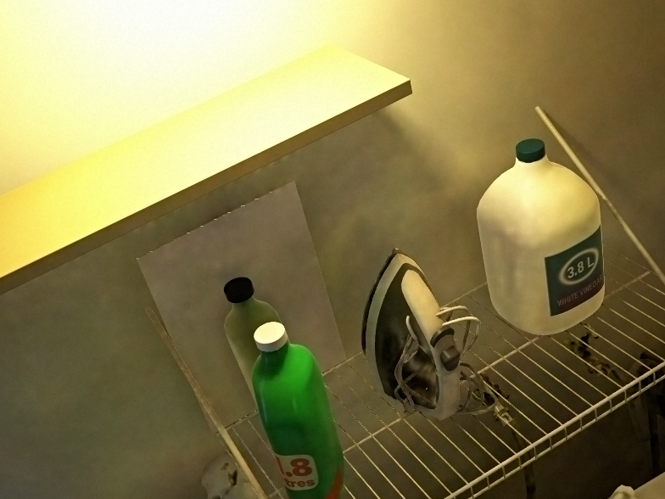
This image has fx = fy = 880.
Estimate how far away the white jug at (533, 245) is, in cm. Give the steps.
Actual span ~ 16.4 cm
Opposite edges: (482, 253), (602, 236)
Span in pixels = sqrt((602 - 482)**2 + (253 - 236)**2) = 121 px
Depth = focal length * actual span / span in pixels = 880 * 16.4 / 121 = 119.3 cm
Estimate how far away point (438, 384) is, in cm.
115.9
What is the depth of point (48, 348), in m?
1.124
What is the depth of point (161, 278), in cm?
115.0
